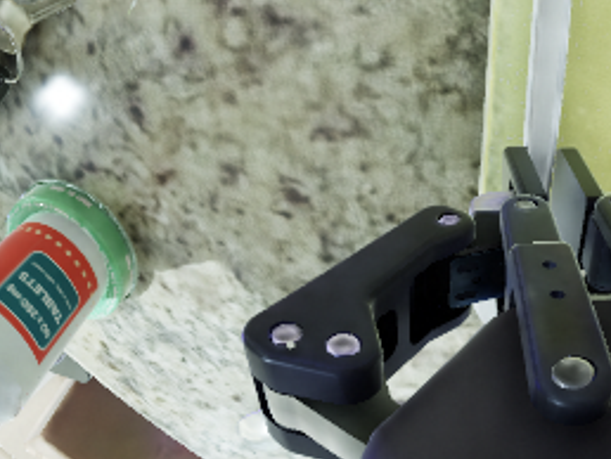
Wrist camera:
What's the depth of the white bottle near (22, 306) in this frame? Use a full sentence. The white bottle near (22, 306) appears at a camera distance of 192 millimeters.
Work out how far the white bottle near (22, 306) is from the green lid near (112, 242). Use a full sentence. The vector from the white bottle near (22, 306) to the green lid near (112, 242) has a length of 59 millimeters.
From where this photo was taken, how far away is point (219, 341)? Use a full sentence. Point (219, 341) lies at roughly 275 millimeters from the camera.
I'd like to know the distance between the spoon near (552, 15) and point (117, 408). Use a full sentence. The distance of the spoon near (552, 15) from point (117, 408) is about 1238 millimeters.
The spoon near (552, 15): more than 320 millimeters from the lens or not? No.
I'd like the distance from the camera to the green lid near (112, 242). Use a full sentence. The green lid near (112, 242) sits 242 millimeters from the camera.
